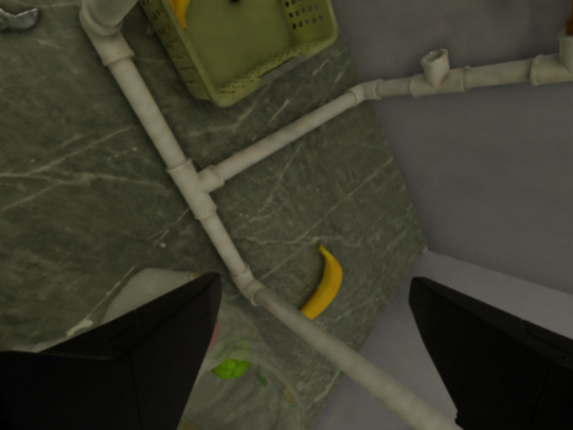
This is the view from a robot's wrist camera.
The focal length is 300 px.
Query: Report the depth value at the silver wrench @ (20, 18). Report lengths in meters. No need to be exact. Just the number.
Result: 0.27
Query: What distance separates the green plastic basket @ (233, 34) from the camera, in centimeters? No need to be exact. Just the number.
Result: 40
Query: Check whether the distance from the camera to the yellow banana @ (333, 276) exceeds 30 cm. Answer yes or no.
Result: Yes.
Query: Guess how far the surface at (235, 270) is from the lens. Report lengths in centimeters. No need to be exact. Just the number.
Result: 45
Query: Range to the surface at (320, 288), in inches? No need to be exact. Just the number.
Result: 24
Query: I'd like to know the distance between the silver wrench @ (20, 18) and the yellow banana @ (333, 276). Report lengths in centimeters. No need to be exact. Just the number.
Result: 55
